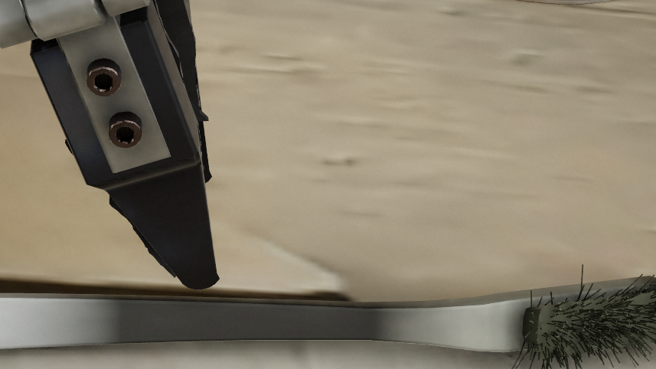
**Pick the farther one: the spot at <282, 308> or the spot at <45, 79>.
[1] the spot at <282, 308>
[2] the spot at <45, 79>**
1

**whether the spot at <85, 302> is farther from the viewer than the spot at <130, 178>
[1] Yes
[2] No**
1

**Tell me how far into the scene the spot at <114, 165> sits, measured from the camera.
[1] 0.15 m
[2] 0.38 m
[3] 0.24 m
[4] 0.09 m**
3

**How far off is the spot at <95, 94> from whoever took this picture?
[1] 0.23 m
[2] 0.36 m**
1

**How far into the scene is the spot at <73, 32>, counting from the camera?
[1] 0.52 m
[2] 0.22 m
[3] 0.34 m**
2

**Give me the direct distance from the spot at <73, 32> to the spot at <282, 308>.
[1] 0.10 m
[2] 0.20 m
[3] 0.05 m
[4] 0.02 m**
1

